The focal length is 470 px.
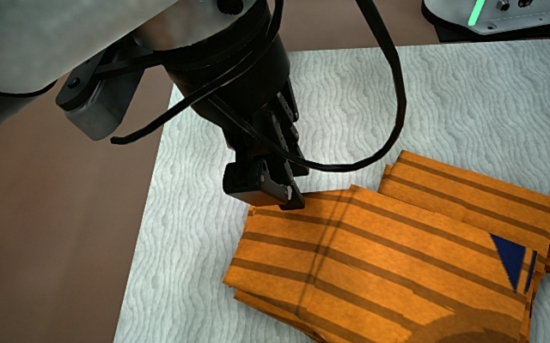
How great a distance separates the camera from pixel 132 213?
555 mm

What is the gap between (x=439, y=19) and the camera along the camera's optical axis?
73.4cm

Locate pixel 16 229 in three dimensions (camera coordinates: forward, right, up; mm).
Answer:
(553, -303, -68)

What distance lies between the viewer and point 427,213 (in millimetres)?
391

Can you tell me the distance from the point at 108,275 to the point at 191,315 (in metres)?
0.162

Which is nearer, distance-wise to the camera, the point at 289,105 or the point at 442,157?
the point at 289,105

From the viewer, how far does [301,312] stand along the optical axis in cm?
35.3

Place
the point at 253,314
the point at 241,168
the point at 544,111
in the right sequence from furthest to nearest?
the point at 544,111 → the point at 253,314 → the point at 241,168

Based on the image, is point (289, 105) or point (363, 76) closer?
point (289, 105)

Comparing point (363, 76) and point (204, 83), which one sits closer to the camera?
point (204, 83)

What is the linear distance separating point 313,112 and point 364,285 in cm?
23.0

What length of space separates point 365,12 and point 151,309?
0.312 metres

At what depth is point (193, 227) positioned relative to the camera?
44.1 centimetres

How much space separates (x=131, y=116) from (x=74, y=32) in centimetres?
55.0

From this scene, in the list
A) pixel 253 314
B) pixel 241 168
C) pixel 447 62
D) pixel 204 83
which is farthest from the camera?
pixel 447 62

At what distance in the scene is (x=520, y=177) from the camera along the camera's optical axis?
452mm

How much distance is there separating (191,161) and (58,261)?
7.44 inches

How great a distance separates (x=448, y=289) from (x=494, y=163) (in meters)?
0.172

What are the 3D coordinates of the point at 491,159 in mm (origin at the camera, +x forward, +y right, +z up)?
(467, 216, 12)

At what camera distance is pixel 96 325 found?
0.470 metres

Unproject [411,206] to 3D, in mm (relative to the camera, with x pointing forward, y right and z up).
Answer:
(397, 115, -29)

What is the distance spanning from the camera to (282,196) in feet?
1.120

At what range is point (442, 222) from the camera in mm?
383
